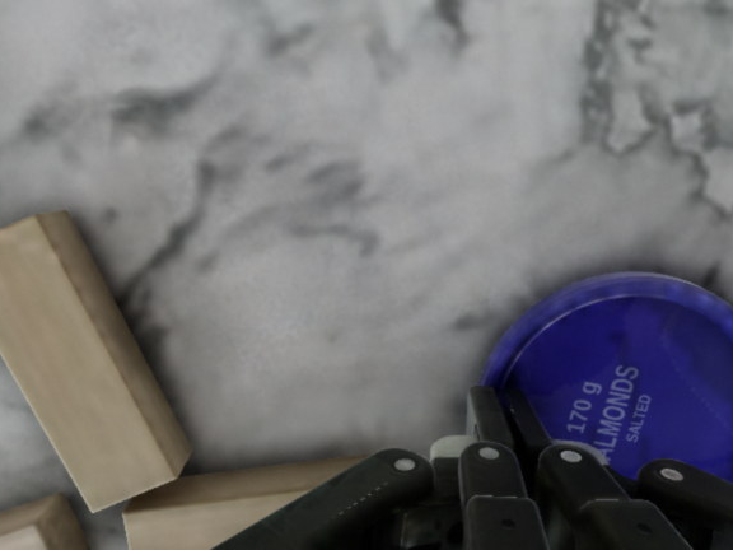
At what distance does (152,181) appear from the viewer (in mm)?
154

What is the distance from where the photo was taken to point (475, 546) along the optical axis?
3.33 inches

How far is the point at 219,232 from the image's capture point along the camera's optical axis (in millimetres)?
157

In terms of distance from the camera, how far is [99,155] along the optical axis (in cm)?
15.3

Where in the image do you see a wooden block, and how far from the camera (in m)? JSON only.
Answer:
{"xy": [23, 266], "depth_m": 0.141}

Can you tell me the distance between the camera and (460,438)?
0.446 ft

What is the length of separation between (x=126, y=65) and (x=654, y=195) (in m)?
0.148

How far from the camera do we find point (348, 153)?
0.508 feet

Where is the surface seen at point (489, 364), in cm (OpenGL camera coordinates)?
(3.5, -2.6, -16.2)

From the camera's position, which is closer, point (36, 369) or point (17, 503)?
point (36, 369)

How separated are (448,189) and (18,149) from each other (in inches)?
4.48

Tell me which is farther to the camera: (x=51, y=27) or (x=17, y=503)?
(x=17, y=503)

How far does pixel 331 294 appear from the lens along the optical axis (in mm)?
162

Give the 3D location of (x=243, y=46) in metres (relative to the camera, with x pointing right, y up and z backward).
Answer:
(-0.032, 0.059, -0.149)

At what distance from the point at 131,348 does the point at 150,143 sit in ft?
0.181

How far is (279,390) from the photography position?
6.54 inches

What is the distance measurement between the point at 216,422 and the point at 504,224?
0.100 metres
